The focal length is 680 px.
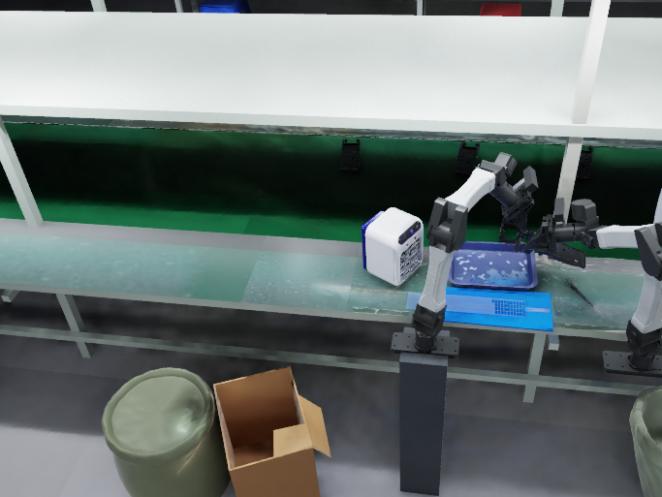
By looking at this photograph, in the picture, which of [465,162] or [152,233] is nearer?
[152,233]

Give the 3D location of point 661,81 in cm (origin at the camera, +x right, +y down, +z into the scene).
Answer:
(104.5, -52.7, 213.3)

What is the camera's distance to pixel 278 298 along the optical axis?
223.8 centimetres

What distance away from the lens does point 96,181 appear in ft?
9.495

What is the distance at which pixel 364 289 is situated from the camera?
224.5cm

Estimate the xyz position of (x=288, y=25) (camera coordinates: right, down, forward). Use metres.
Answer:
(-0.169, -0.882, 2.697)

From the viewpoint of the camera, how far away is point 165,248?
2478 millimetres

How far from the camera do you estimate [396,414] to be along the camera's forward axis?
8.966ft

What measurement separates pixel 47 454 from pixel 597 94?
240.0 centimetres

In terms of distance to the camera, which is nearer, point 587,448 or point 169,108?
point 169,108

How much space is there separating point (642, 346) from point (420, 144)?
1.401 m

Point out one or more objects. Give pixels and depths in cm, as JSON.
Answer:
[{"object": "white appliance", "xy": [397, 232], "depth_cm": 212.3}, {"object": "blue tray", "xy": [499, 259], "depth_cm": 230.8}, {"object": "blue mat", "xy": [518, 316], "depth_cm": 209.7}, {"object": "black housing", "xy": [345, 153], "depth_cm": 289.9}, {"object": "post", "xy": [587, 65], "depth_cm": 184.7}]

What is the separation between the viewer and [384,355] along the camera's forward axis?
2983 mm

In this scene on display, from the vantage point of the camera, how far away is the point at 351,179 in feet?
9.149

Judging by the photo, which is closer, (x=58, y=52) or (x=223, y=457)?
(x=223, y=457)

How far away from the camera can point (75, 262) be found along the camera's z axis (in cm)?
245.4

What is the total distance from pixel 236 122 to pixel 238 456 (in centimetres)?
128.4

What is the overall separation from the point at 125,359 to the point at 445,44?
75.46 inches
